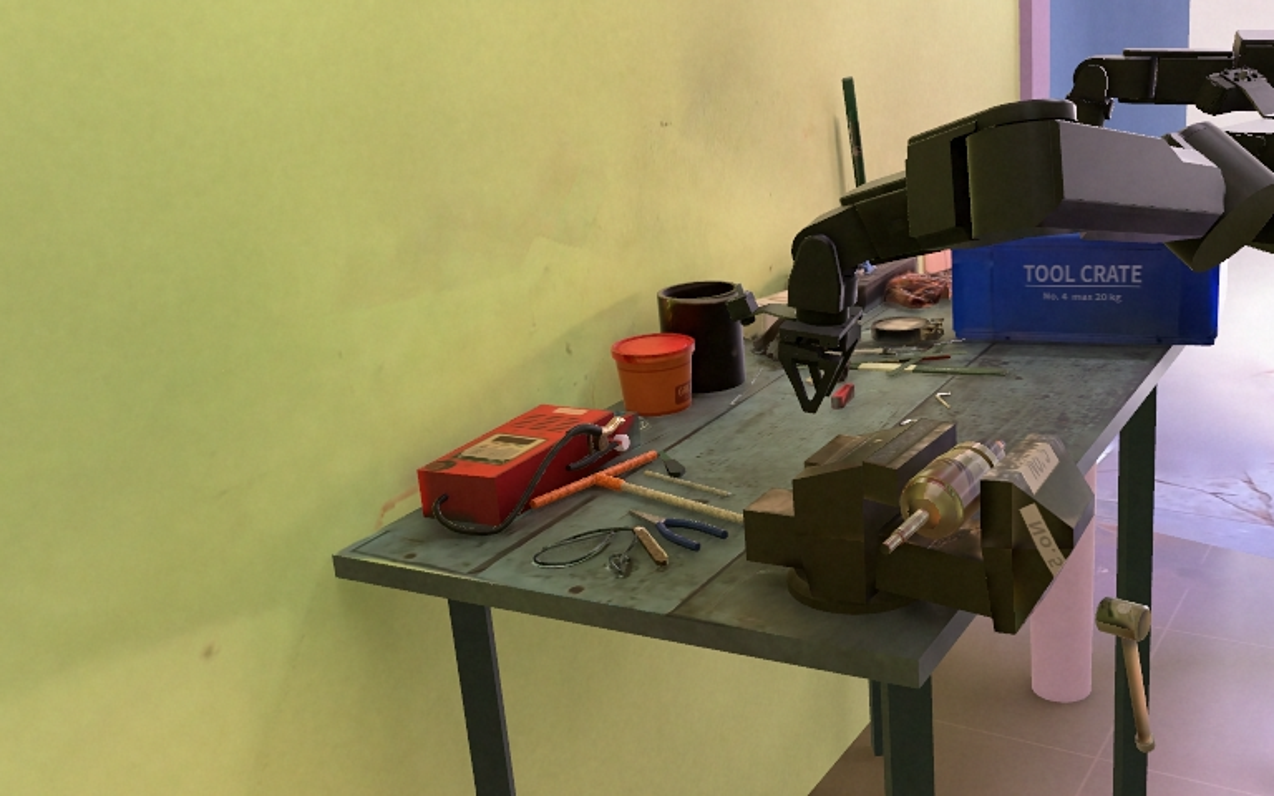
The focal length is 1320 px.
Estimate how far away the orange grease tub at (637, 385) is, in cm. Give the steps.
True size ≈ 10.0 cm
Edges: (620, 389), (691, 383)
Size in pixels = √((691 − 620)² + (389 − 383)²) = 71 px
Depth = focal length × true size ÷ size in pixels = 1320 × 10.0 ÷ 71 = 185.9 cm
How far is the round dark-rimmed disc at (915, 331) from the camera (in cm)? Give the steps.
True size ≈ 11.1 cm
Edges: (871, 331), (943, 331)
Size in pixels = 943 − 871 = 72 px
Depth = focal length × true size ÷ size in pixels = 1320 × 11.1 ÷ 72 = 203.5 cm
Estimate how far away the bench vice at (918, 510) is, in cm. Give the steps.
True size ≈ 17.4 cm
Edges: (907, 605), (930, 419)
Size in pixels = √((930 − 907)² + (605 − 419)²) = 187 px
Depth = focal length × true size ÷ size in pixels = 1320 × 17.4 ÷ 187 = 122.8 cm
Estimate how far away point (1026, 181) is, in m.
1.066
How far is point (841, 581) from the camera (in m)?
1.204
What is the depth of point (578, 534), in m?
1.450
